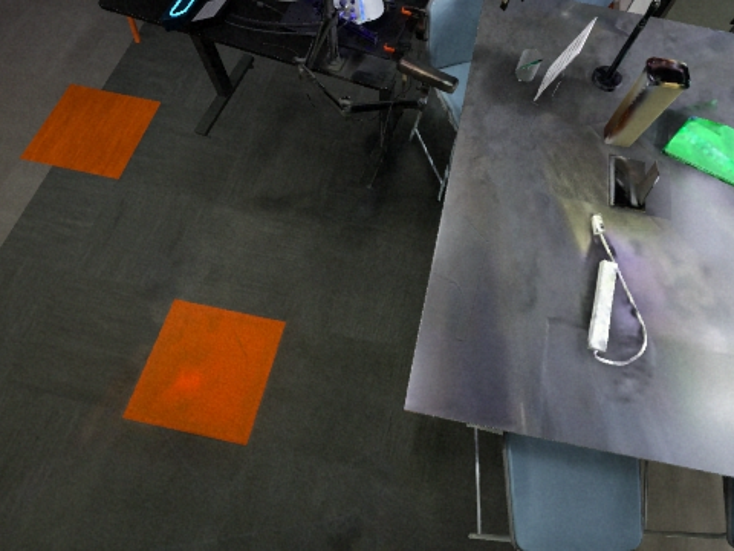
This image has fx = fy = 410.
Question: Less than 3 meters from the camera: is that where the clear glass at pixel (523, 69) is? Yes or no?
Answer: Yes.

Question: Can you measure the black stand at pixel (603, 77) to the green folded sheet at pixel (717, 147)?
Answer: 0.50 meters.

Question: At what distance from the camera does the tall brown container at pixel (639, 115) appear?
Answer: 1.28 meters.

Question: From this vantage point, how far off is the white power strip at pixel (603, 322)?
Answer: 1.17 meters.

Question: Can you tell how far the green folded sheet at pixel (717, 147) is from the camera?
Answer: 1.41 meters.

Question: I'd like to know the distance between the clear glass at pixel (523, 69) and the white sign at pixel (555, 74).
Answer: 0.15 meters.

